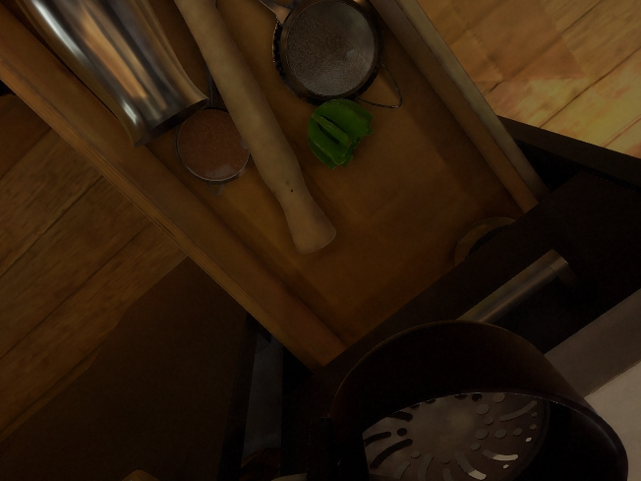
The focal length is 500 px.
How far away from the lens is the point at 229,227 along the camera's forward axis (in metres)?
0.51

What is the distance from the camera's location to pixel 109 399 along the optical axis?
623mm

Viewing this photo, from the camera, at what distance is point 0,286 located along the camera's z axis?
1160mm

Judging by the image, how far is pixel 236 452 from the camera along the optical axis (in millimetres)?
345

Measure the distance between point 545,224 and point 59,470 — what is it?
0.56m

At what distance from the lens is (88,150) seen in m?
0.39

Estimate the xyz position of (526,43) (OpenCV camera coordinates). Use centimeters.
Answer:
(43.2, -41.2, 103.4)

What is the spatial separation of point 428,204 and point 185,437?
12.31 inches

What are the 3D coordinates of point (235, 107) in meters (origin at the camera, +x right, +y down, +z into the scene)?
(-0.073, -0.114, 0.428)

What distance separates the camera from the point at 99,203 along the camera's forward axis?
1.10 metres

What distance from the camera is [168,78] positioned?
38.3 cm

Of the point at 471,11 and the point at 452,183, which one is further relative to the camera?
the point at 471,11

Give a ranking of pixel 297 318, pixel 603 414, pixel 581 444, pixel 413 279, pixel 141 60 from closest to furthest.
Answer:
pixel 581 444 → pixel 603 414 → pixel 141 60 → pixel 297 318 → pixel 413 279

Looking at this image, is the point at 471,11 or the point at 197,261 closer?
the point at 197,261

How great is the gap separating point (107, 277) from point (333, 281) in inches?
32.14

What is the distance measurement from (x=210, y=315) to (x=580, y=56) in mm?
953

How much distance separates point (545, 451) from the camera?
0.17m
